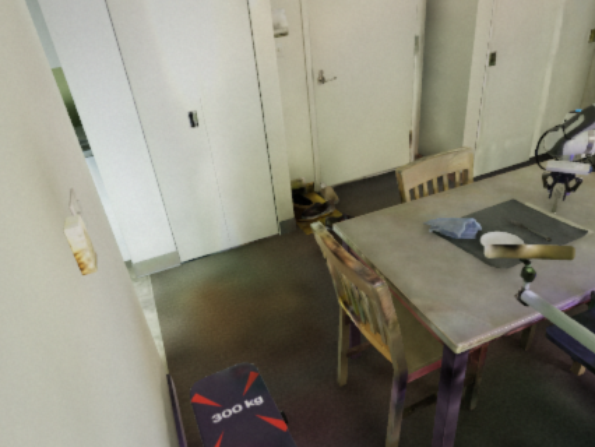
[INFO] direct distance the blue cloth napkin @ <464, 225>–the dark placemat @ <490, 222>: 0.15m
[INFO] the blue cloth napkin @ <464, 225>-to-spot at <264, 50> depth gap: 0.97m
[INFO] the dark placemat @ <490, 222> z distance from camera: 1.66m
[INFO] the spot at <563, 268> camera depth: 1.38m
